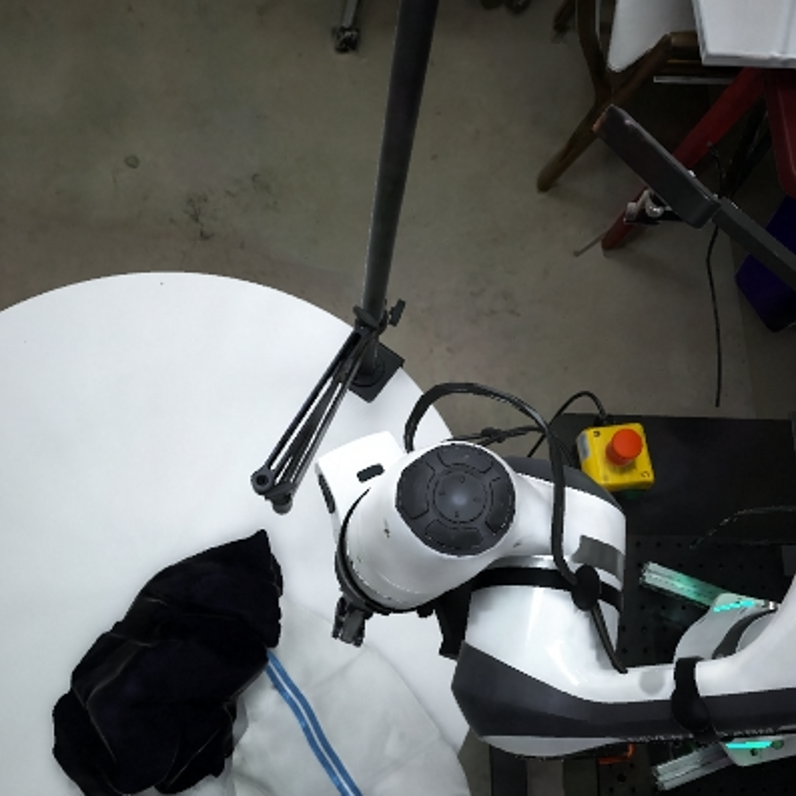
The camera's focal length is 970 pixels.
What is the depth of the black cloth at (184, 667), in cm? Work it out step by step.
Actual size ≈ 18.4 cm
Endpoints: (110, 630), (240, 695)
Size in pixels = √((240 - 110)² + (695 - 630)²) = 145 px
Depth = focal length × actual size / size in pixels = 970 × 18.4 / 145 = 123.1 cm
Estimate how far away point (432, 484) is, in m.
0.57
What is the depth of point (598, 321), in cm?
222.8
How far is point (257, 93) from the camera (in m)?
2.35
